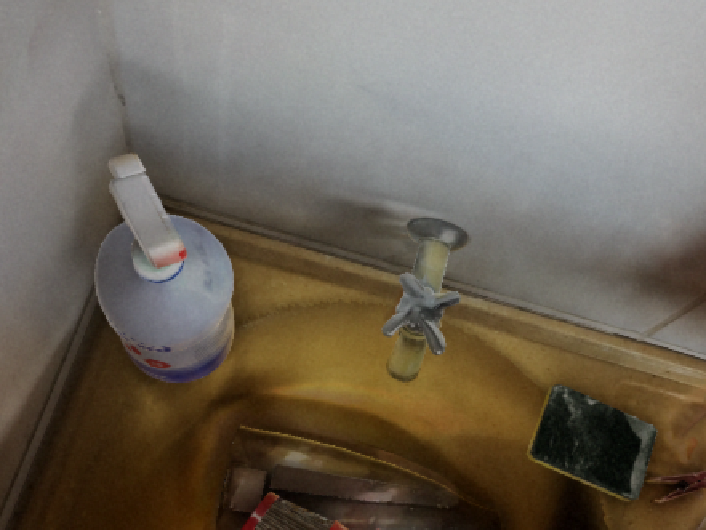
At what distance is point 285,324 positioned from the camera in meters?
0.830

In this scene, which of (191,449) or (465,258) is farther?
(191,449)

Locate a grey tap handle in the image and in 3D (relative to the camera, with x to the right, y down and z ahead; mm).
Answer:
(423, 306), at (49, 28, 636)

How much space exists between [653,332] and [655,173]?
0.920 ft

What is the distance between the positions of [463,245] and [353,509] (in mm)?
285

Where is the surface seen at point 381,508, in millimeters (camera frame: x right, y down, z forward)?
(28, 218, 854)

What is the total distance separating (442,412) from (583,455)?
0.170m

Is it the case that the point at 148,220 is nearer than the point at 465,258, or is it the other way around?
the point at 148,220

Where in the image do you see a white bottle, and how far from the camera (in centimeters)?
(157, 325), 60.8 centimeters

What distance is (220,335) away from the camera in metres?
0.716

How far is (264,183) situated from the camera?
708 millimetres

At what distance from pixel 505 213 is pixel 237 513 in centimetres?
37.4

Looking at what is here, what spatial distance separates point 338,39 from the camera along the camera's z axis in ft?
1.651

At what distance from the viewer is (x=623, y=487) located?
772 millimetres

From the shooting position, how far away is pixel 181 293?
601 millimetres

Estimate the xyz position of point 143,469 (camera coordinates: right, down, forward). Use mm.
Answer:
(-174, 172, 833)

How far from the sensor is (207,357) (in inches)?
28.67

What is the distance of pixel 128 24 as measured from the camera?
1.805 feet

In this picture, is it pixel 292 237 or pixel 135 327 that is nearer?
pixel 135 327
